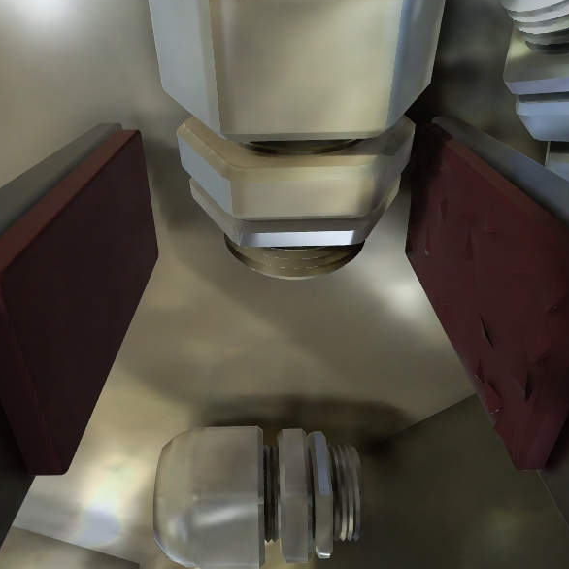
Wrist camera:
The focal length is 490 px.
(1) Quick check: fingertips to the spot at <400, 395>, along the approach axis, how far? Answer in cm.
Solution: 1.8 cm from the fingertips.
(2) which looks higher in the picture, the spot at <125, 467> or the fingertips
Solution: The fingertips are higher in the picture.
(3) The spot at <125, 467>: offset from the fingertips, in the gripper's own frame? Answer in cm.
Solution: Move 4.3 cm left, 9.3 cm down and 2.3 cm forward.
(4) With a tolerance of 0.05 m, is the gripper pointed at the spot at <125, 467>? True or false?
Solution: false
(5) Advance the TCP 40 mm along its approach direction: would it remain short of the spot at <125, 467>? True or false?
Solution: false
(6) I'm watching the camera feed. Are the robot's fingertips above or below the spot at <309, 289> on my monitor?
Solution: The robot's fingertips appear above the spot at <309, 289> in the frame.
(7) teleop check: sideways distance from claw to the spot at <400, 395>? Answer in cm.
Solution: Looks like 3.1 cm right.
